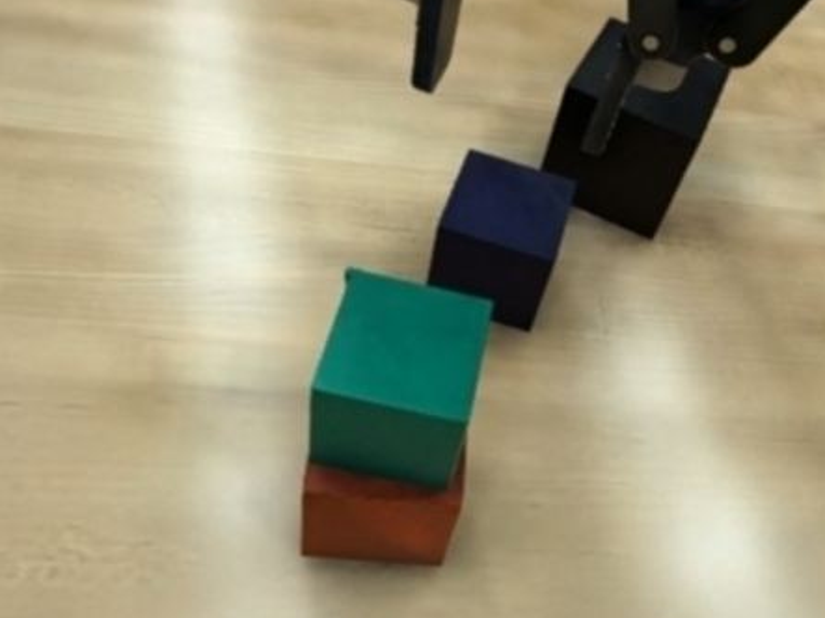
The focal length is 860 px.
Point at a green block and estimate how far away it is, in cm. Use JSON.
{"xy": [418, 427], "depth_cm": 24.1}
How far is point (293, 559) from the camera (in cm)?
29.8
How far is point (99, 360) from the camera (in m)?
0.330
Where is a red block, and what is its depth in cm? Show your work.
Location: (364, 527)
Endpoints: (303, 488), (461, 500)
Span in the image = sqrt((461 - 303)^2 + (500 - 488)^2) = 158 px
Physical span: about 4.8 cm
Depth = focal length * physical span / span in the image = 860 * 4.8 / 158 = 26.1 cm
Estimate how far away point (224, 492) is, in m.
0.308
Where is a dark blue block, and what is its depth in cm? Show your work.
Location: (520, 216)
Endpoints: (439, 220), (556, 259)
Span in the image = sqrt((556 - 439)^2 + (259 - 220)^2) = 123 px
Physical span: about 4.9 cm
Depth = focal length * physical span / span in the image = 860 * 4.9 / 123 = 34.3 cm
